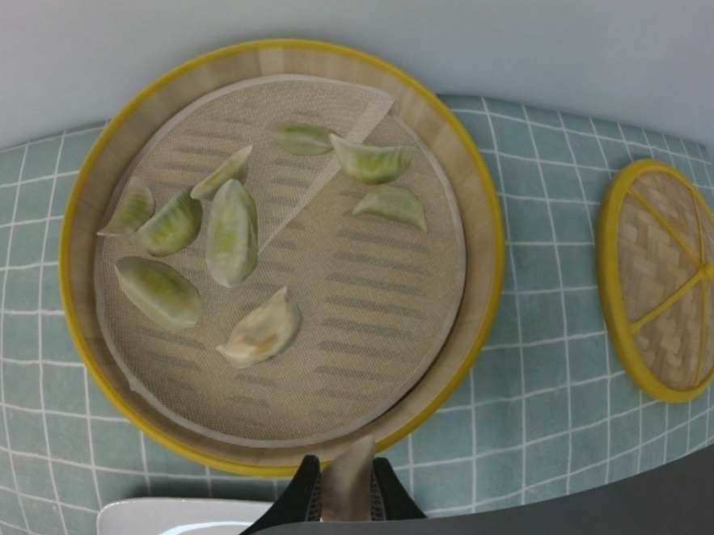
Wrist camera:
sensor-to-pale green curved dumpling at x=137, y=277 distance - 19 cm
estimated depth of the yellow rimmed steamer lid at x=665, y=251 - 27 cm
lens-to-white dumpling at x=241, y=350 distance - 19 cm
